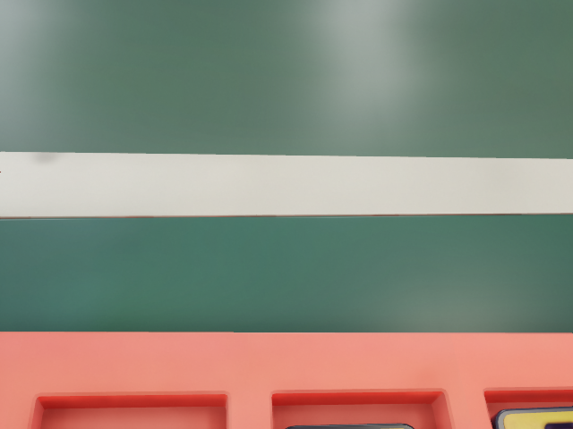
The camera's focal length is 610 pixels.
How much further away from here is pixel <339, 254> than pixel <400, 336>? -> approximately 0.050m
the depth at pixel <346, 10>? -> approximately 0.386m
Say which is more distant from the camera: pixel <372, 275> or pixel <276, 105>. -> pixel <276, 105>
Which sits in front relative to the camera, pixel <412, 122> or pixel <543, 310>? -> pixel <543, 310>
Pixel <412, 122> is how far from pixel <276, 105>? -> approximately 0.075m
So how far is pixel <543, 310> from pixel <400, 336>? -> approximately 0.087m
